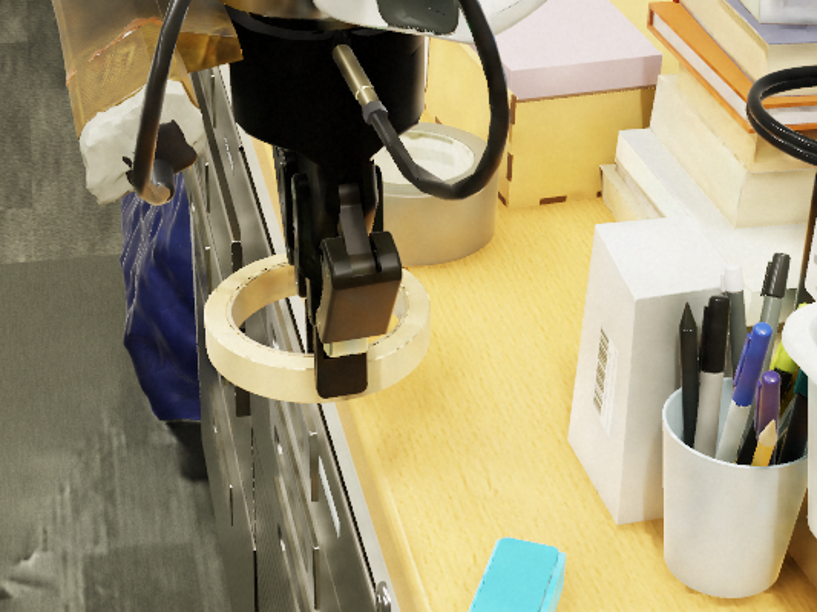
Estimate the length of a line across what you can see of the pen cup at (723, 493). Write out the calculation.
Actual span ≈ 6.1 cm
Edges: (663, 493), (804, 493)
Span in the image = 804 − 663 = 141 px
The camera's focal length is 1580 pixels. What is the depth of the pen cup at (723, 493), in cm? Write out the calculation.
Distance from the camera = focal length × actual span ÷ span in the image = 1580 × 6.1 ÷ 141 = 68.4 cm
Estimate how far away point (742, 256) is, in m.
0.869
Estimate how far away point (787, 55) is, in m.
0.833
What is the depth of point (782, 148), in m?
0.702
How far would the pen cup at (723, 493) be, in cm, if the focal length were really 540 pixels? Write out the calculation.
Distance from the camera = focal length × actual span ÷ span in the image = 540 × 6.1 ÷ 141 = 23.4 cm
